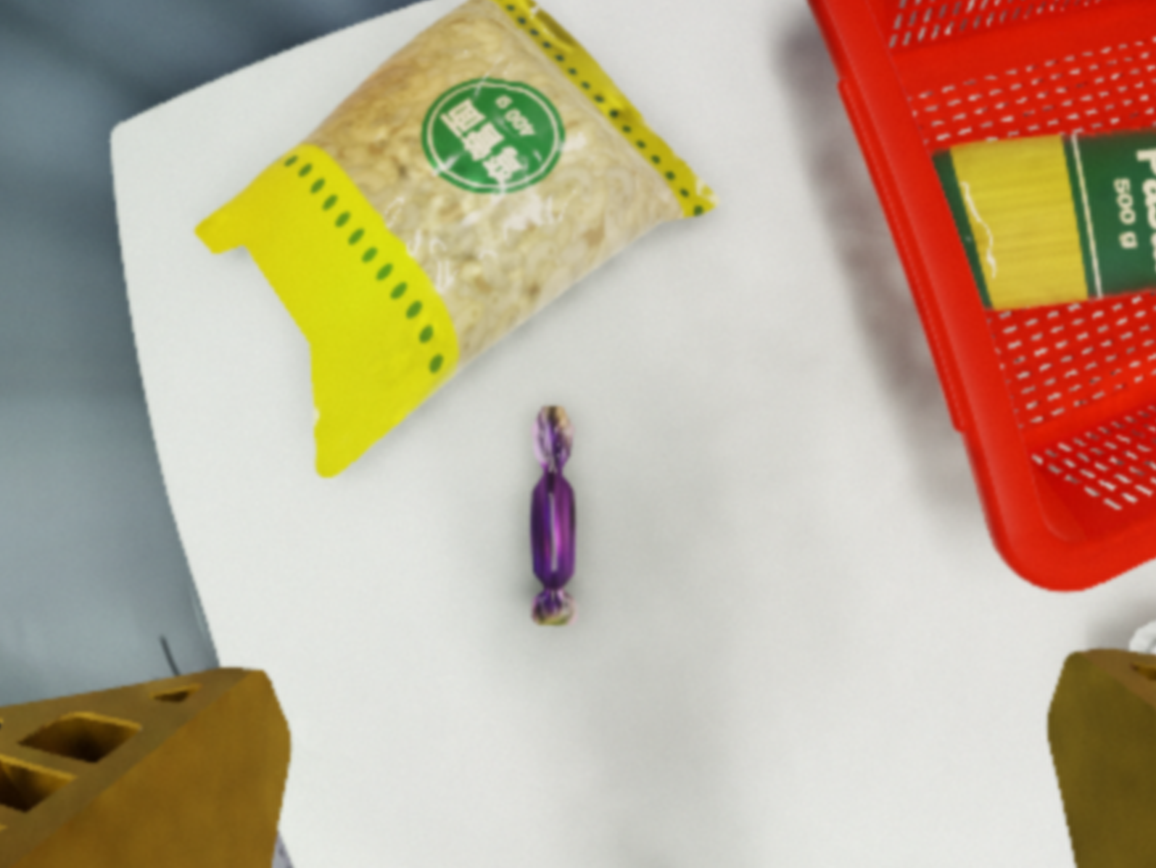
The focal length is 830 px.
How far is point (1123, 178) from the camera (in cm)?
32.8
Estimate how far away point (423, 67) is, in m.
0.324
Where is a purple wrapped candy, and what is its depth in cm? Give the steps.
Location: (558, 560)
Edge pixels: (554, 406), (554, 625)
Apparent size = 625 − 406 = 219 px
Physical size ≈ 9.6 cm
Depth = focal length × physical size / apparent size = 830 × 9.6 / 219 = 36.4 cm
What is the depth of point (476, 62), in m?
0.323
